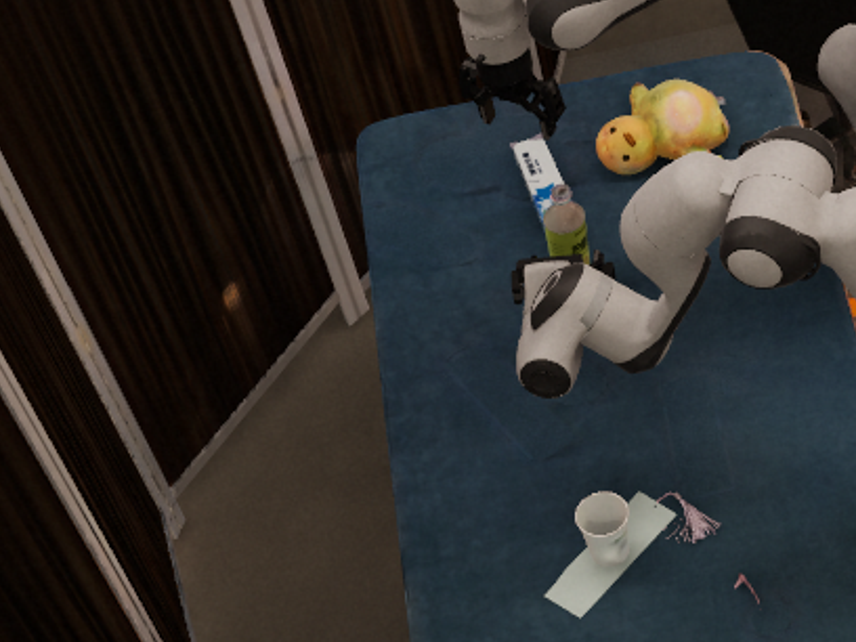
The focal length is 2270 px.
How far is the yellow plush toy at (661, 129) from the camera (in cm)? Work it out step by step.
Physical size: about 11.3 cm
Endpoints: (650, 90), (670, 158)
Size in pixels = sqrt((670 - 650)^2 + (158 - 90)^2) = 71 px
Distance = focal length * physical size / size in pixels = 2270 * 11.3 / 71 = 361.3 cm
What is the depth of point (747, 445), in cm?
325.0
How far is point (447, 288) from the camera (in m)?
3.505
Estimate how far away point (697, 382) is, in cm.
333.1
